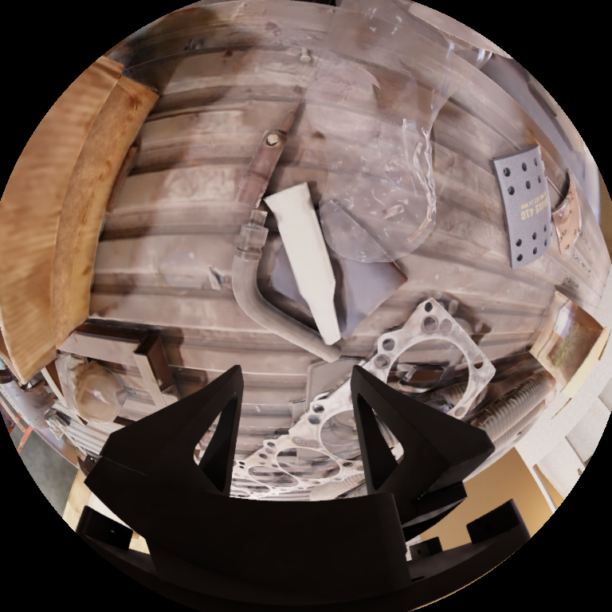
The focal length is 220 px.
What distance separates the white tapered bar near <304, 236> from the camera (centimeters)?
About 22.6 centimeters

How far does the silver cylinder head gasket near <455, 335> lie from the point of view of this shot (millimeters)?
About 289 millimeters

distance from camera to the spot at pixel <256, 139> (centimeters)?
About 19.3 centimeters

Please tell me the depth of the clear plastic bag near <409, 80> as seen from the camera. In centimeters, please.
About 8.2 centimeters

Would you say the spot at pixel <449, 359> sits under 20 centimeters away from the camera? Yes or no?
No

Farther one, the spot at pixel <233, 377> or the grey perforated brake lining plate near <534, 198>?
The grey perforated brake lining plate near <534, 198>

